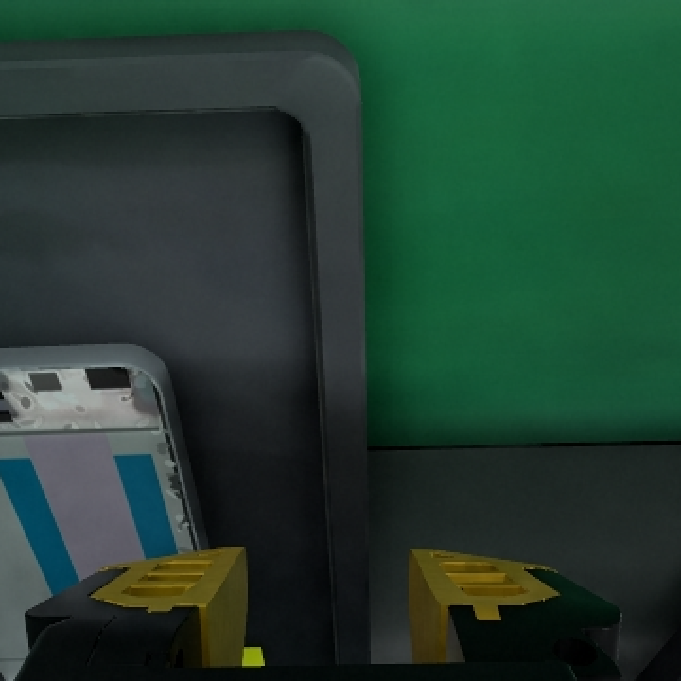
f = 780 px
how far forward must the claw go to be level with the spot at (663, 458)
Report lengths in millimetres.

Estimated 29 mm.

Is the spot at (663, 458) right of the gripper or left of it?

Should be right.

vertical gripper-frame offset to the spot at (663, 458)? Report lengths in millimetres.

Roughly 17 mm up.

